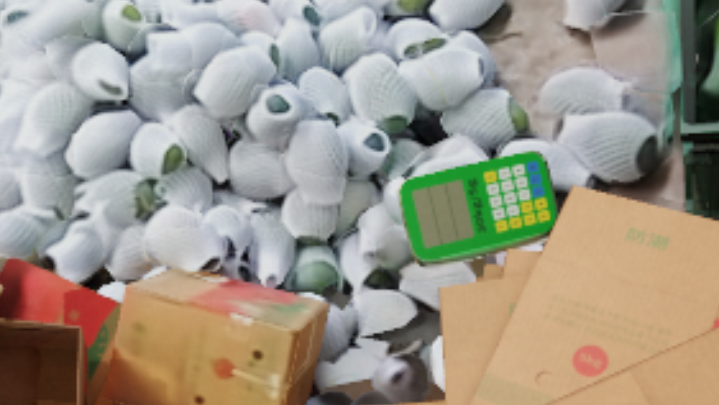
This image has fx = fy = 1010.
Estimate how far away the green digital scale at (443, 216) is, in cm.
159.4
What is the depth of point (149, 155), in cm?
200.2
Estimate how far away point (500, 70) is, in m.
2.174
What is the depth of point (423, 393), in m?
1.864
